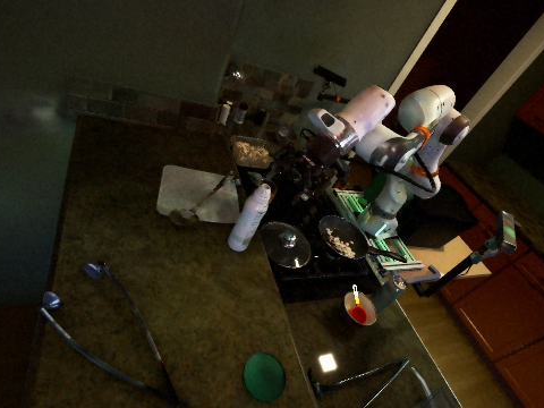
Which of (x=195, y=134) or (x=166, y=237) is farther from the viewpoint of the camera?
(x=195, y=134)

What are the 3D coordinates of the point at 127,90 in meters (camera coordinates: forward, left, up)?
(0.908, 0.425, 0.335)

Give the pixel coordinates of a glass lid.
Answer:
(278,239)

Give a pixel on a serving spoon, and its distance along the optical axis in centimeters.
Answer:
(184, 221), 76.7 centimeters

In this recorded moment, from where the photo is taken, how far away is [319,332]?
896 mm

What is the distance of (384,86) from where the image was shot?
72.22 inches

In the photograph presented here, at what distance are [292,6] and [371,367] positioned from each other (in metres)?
1.448

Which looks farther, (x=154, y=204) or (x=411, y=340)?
(x=411, y=340)

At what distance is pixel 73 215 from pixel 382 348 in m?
0.918

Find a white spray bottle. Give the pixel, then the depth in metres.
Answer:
(255, 209), 0.679 metres

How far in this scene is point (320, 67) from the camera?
1.495 metres

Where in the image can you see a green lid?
[264, 381]

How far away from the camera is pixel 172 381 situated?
524mm

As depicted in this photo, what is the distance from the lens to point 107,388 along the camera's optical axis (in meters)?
0.484

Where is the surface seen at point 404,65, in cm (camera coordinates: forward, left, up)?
(175.5, -76.0, 79.8)

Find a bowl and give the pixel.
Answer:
[368,311]

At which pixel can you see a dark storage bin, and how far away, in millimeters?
(433, 206), 1481 millimeters

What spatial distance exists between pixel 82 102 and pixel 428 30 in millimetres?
1698

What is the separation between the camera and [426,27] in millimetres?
1637

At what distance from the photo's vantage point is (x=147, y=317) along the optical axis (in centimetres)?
58.2

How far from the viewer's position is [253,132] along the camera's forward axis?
162.3 cm

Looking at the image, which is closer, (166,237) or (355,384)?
(166,237)

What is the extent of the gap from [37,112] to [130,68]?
0.298 m
